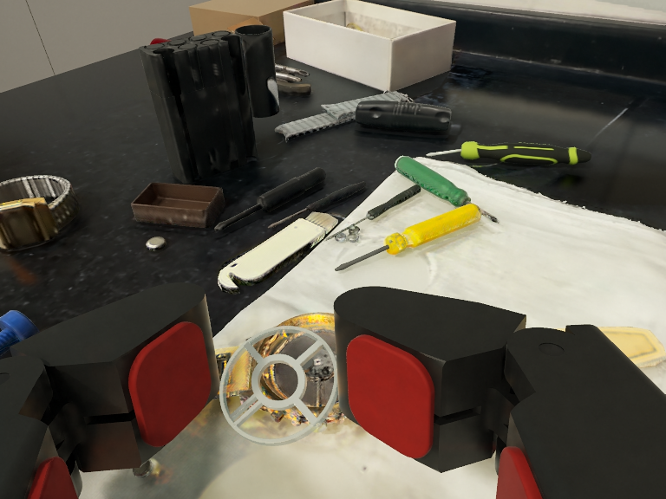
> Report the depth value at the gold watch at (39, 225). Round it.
28 centimetres
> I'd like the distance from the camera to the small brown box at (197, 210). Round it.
29 centimetres
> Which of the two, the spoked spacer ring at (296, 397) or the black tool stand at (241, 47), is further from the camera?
The black tool stand
